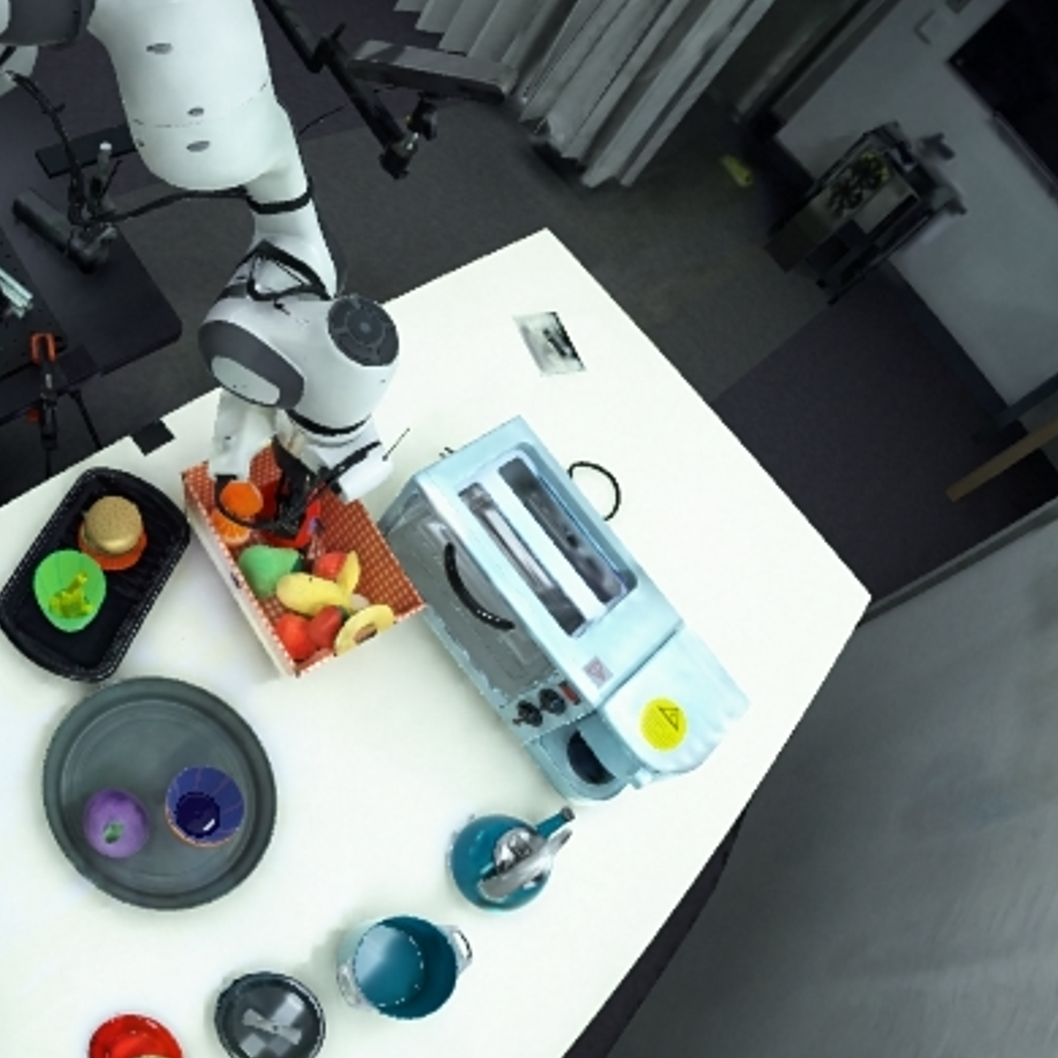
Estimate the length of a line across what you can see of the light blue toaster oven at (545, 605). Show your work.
Actual size ≈ 43.7 cm
Opposite edges: (435, 461), (675, 775)
Apparent size = √((675 − 435)² + (775 − 461)²) = 395 px
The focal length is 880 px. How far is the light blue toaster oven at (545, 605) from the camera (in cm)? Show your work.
Depth = focal length × actual size / apparent size = 880 × 43.7 / 395 = 97.4 cm
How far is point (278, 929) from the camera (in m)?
0.798
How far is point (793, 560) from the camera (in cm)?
149.2
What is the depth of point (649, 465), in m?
1.433
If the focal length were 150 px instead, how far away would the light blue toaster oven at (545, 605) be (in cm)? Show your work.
Depth = focal length × actual size / apparent size = 150 × 43.7 / 395 = 16.6 cm
